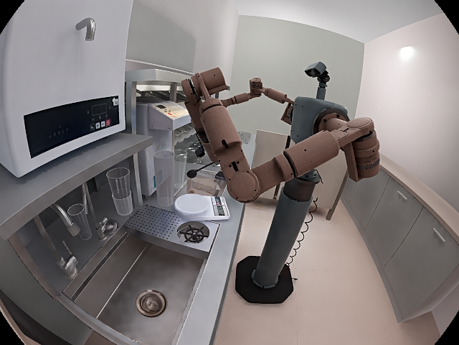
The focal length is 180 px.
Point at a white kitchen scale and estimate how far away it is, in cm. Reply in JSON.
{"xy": [212, 210], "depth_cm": 72.7}
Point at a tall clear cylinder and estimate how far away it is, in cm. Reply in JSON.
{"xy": [163, 164], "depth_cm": 65.5}
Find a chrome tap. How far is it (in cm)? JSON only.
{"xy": [67, 264], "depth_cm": 33.4}
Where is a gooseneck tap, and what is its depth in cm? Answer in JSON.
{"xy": [83, 187], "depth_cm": 35.2}
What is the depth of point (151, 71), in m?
0.48
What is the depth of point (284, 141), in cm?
178.7
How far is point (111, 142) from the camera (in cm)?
46.8
